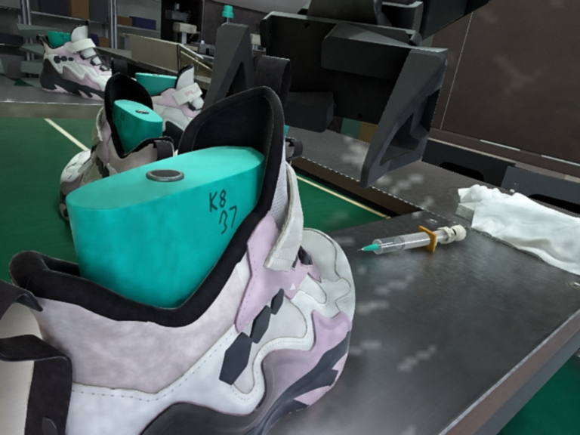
| relative depth the sneaker seen at [66, 53] wrt the syringe seen at [458, 235] | 54 cm |
| camera depth of the white paper towels seen at [550, 230] | 52 cm |
| the point at [229, 250] depth value | 15 cm |
| depth at the point at [194, 34] | 170 cm |
| the point at [407, 344] z distance from camera | 31 cm |
| the point at [208, 433] depth | 15 cm |
| depth at the point at [471, 433] | 30 cm |
